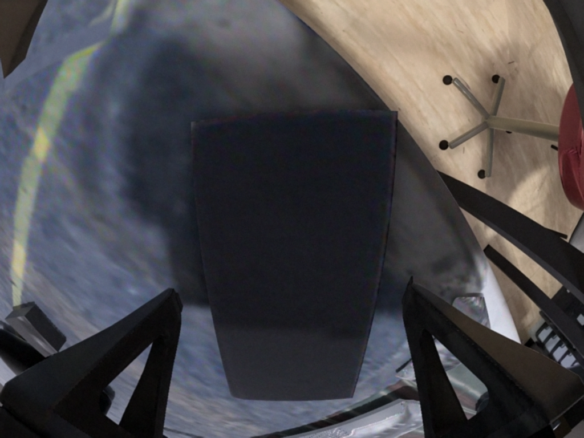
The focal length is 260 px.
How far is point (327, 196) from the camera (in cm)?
7.9
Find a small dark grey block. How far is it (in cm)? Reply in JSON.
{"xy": [39, 336], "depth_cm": 11.9}
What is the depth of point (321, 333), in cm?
10.3
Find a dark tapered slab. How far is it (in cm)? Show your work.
Position in the image: (300, 290)
Endpoints: (201, 255), (384, 255)
Size in pixels = 384 - 201 = 183 px
Actual size ≈ 6.4 cm
Distance = focal length × actual size / size in pixels = 260 × 6.4 / 183 = 9.1 cm
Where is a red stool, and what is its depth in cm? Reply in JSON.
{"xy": [574, 170], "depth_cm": 29.5}
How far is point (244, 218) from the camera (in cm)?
8.2
